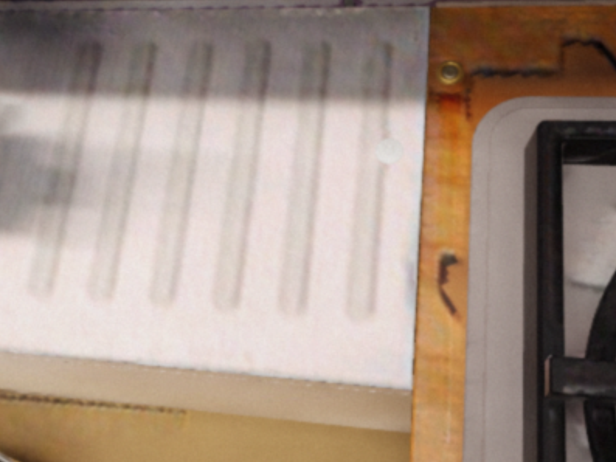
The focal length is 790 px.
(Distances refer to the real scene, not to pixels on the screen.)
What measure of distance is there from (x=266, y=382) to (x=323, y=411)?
0.052 metres

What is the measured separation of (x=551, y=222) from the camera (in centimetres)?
19.4

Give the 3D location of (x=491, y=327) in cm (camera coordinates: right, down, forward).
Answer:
(4.6, 2.4, 20.1)

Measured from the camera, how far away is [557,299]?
187mm

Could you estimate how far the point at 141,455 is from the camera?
300 mm

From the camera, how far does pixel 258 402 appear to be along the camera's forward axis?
26.0 centimetres

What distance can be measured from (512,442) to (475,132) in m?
0.084

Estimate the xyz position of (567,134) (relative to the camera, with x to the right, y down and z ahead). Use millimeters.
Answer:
(64, -24, 201)

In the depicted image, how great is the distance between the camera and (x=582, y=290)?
202 mm

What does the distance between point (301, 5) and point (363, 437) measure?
0.510 ft

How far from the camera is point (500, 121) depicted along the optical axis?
0.220 m

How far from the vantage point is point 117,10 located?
257 millimetres

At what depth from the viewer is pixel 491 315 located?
0.663 feet

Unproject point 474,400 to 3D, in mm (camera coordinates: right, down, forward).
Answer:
(41, 42, 196)

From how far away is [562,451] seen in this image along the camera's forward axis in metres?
0.175

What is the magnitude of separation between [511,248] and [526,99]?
0.146 ft
